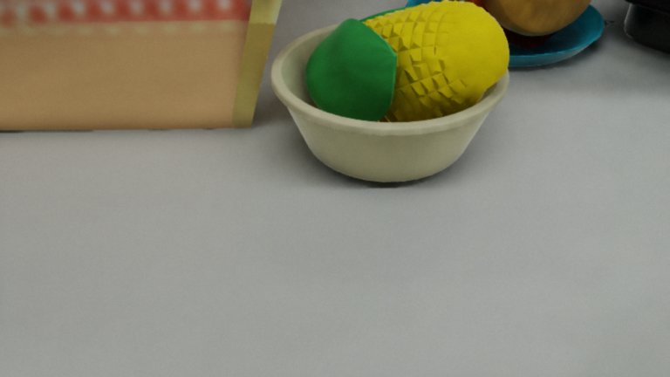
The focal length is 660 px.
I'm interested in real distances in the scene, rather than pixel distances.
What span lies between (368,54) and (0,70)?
5.59 inches

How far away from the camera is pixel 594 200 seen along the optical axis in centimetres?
23.0

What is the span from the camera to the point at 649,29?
1.046ft

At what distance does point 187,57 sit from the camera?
0.246 metres

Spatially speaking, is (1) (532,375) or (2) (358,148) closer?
(1) (532,375)

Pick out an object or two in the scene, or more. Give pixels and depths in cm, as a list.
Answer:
- cream bowl (344, 145): 22.1 cm

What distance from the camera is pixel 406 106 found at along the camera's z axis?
227 mm

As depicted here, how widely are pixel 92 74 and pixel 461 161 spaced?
0.472 feet

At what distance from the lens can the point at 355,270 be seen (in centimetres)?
20.4

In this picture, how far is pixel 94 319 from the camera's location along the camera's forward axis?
189mm

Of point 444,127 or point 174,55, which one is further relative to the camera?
point 174,55

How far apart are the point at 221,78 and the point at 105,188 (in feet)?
0.194

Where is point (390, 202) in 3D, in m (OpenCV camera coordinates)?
(0.019, 0.005, 0.231)

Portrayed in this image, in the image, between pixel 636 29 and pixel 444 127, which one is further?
pixel 636 29

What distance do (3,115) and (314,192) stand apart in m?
0.133

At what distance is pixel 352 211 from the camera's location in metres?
0.227

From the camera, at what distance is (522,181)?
23.9 cm

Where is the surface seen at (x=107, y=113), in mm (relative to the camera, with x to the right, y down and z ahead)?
(-91, -30, 264)
